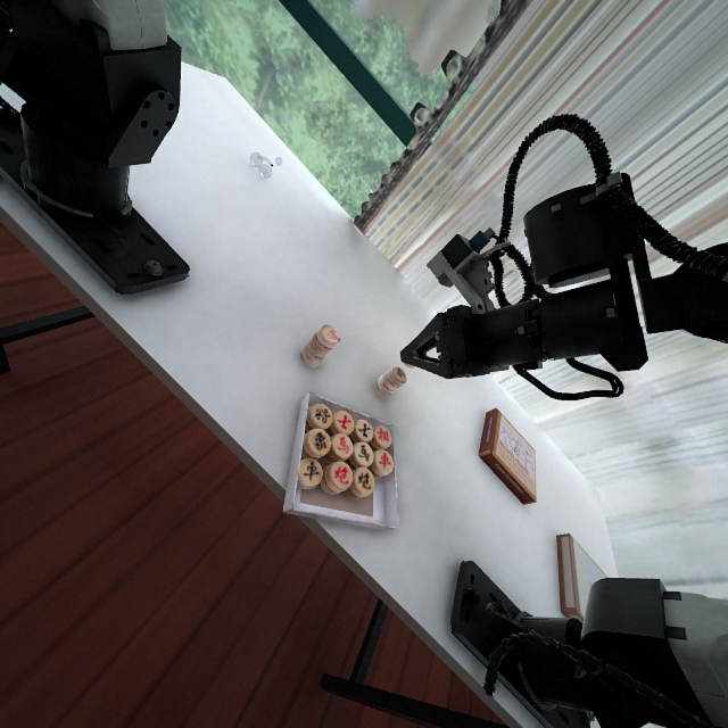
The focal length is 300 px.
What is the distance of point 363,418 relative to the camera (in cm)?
33.8

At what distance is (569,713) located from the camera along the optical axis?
301mm

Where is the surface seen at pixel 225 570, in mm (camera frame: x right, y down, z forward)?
(-364, 543, 782)

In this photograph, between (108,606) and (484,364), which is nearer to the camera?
(484,364)

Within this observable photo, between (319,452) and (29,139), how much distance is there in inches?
12.59

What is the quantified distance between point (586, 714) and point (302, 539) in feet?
2.568

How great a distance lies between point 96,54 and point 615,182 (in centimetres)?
33.6

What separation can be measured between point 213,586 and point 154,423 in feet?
1.511

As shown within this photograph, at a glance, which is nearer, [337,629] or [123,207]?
[123,207]

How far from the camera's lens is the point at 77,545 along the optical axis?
65.1 cm

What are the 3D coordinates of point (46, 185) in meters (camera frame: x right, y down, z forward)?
(-0.250, -0.140, 0.234)

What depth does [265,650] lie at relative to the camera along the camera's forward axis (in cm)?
74.9

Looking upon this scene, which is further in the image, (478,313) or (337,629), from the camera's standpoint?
(337,629)

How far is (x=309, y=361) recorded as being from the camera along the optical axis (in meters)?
0.343

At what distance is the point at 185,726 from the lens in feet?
2.014

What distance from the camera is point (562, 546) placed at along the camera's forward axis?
1.528 feet

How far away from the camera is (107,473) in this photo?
740 millimetres

